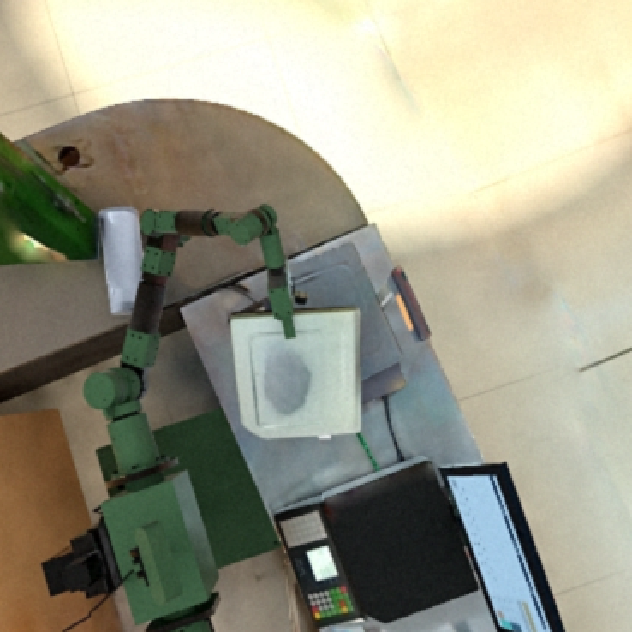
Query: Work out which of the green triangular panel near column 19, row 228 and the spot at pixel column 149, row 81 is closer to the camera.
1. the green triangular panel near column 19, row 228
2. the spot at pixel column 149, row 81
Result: 1. the green triangular panel near column 19, row 228
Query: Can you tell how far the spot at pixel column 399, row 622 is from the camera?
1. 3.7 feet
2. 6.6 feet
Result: 2. 6.6 feet
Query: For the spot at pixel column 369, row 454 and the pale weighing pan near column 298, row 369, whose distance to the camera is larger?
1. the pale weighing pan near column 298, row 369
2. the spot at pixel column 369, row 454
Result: 2. the spot at pixel column 369, row 454
